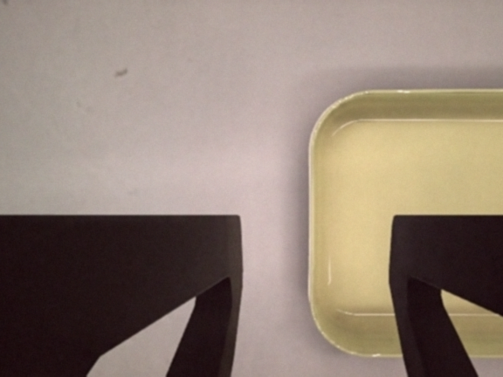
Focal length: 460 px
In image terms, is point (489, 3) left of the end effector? No
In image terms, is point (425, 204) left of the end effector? No
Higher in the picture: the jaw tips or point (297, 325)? The jaw tips
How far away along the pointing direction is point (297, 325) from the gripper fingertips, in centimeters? 6.1
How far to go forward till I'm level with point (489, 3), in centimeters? 8.4
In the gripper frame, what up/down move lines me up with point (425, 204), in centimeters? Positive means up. -1.6
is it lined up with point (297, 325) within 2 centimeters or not No
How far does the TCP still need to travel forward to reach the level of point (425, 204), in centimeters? 6.8
